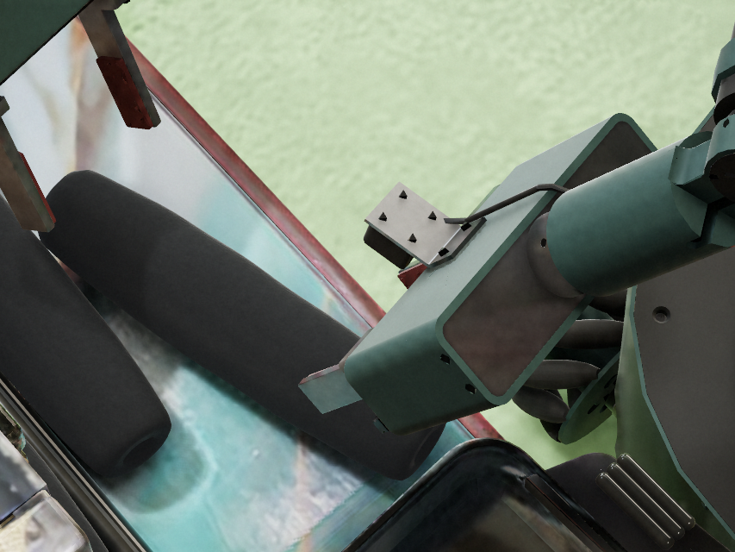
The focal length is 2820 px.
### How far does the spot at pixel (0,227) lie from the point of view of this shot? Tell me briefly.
The depth of the spot at pixel (0,227) is 1.38 metres.

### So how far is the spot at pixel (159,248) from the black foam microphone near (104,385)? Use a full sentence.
The vector from the spot at pixel (159,248) to the black foam microphone near (104,385) has a length of 0.07 metres.

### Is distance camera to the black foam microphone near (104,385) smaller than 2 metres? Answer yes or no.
Yes

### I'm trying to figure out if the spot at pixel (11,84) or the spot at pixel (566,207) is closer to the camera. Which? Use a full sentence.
Checking the spot at pixel (11,84) against the spot at pixel (566,207), the one with less depth is the spot at pixel (566,207).

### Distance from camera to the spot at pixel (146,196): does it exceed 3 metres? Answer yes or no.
No

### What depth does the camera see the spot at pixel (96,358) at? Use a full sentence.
The spot at pixel (96,358) appears at a camera distance of 1.35 metres.

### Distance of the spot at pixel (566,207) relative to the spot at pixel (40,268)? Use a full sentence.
distance from the spot at pixel (40,268) to the spot at pixel (566,207) is roughly 0.33 metres

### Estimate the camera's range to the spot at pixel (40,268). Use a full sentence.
The image puts the spot at pixel (40,268) at a depth of 1.37 metres.

